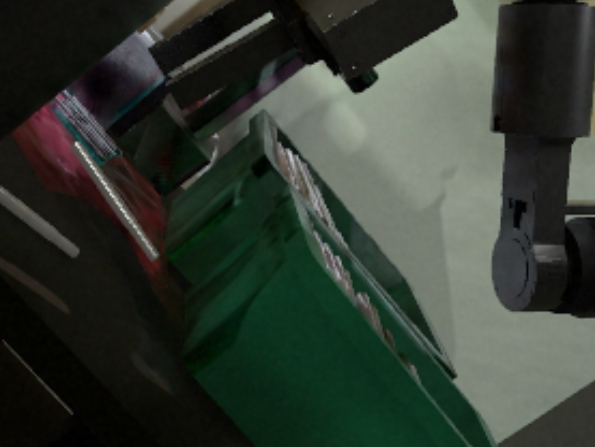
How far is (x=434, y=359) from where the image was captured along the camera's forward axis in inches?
39.99

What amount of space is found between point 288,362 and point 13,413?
0.616 metres

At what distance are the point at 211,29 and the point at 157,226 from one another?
1.039 feet

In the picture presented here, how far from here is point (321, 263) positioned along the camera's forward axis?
0.797 metres

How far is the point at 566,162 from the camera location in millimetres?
780

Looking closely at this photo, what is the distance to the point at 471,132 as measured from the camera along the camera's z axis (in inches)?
48.02

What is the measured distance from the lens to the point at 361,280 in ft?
3.195

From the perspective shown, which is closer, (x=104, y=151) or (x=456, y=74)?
(x=104, y=151)

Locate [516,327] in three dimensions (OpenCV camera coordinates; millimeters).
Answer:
(264, 126, 1301)

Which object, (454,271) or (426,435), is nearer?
(426,435)

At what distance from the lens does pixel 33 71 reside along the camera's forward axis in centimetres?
31.8

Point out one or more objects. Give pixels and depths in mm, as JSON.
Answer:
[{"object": "green tray", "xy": [344, 420], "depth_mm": 843}, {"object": "rod", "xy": [33, 222], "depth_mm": 746}]

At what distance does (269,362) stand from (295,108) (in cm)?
44.2

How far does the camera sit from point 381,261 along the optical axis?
47.57 inches

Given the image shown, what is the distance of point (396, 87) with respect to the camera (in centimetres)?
119.8

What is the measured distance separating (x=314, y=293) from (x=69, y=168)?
0.825 feet

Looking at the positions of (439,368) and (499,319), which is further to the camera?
(499,319)

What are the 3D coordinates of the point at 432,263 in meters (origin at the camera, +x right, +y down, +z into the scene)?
(0.159, 0.047, 1.268)
